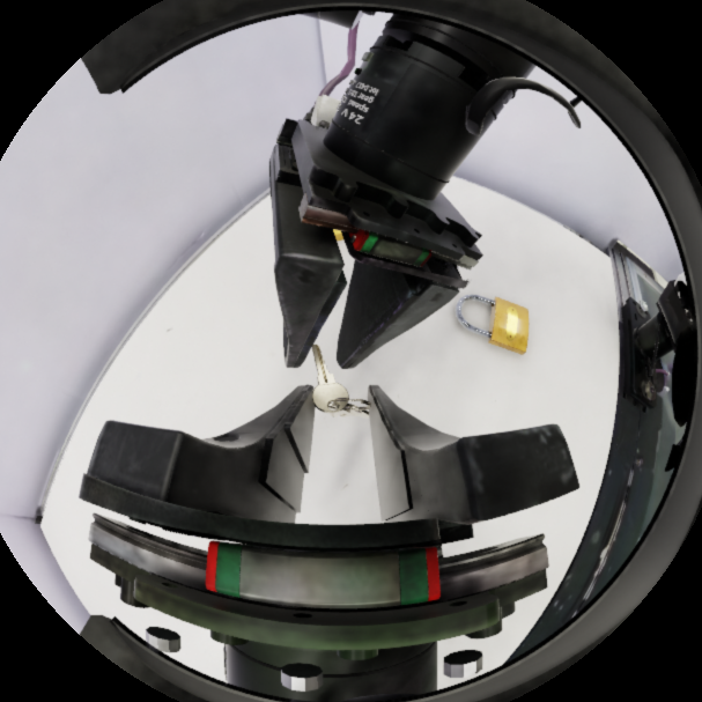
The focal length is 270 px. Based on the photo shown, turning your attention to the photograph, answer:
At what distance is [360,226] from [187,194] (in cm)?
46.1

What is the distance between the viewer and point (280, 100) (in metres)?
0.372

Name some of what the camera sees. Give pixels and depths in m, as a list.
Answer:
- large brass padlock (516, 337): 0.285 m

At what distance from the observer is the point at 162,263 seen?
379 millimetres

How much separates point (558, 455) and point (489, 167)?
2.138 ft

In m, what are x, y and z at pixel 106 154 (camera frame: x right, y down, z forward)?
(-0.330, -0.266, 0.184)

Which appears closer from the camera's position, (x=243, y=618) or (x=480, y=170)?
(x=243, y=618)

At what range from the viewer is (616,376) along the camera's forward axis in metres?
0.264

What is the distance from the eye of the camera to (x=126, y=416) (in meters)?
0.282

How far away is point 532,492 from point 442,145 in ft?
0.327

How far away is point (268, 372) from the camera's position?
0.302m

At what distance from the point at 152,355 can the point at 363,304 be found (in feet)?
1.154

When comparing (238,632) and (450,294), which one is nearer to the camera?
(238,632)

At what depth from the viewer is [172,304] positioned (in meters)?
0.360

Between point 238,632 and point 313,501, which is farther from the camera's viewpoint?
point 313,501

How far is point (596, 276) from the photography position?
343 millimetres

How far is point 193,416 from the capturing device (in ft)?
0.924

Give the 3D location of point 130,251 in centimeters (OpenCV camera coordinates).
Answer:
(-35.2, -15.8, 30.8)
